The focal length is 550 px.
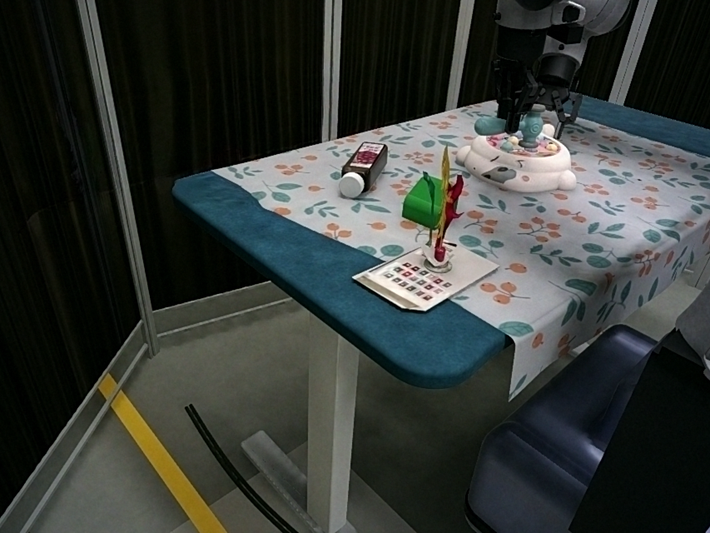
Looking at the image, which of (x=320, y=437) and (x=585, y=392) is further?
(x=585, y=392)

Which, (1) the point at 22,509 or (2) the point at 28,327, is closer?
(2) the point at 28,327

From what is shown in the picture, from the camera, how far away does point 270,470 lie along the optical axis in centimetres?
131.7

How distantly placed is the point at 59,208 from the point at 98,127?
0.740 ft

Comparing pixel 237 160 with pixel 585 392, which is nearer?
pixel 585 392

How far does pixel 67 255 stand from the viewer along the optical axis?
117.6cm

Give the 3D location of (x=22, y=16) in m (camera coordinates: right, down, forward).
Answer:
(-0.586, -0.440, 0.967)

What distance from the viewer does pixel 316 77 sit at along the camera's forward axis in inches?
58.31

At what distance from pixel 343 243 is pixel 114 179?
2.546 feet

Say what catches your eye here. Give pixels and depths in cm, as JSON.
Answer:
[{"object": "dark brown bottle", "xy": [364, 163], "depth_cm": 96.3}, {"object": "white printed flat pack", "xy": [385, 278], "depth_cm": 73.9}, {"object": "light blue toy hammer", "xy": [533, 122], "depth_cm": 95.0}]

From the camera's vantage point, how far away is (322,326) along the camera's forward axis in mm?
900

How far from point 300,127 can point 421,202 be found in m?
0.769

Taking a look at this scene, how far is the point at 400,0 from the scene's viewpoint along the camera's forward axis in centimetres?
155.0

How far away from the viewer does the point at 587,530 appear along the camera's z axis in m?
0.832

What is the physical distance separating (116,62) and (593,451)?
127.0 centimetres

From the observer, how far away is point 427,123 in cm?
130.0

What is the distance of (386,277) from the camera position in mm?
741

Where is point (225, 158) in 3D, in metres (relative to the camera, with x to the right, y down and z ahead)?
(-0.346, -0.289, 1.471)
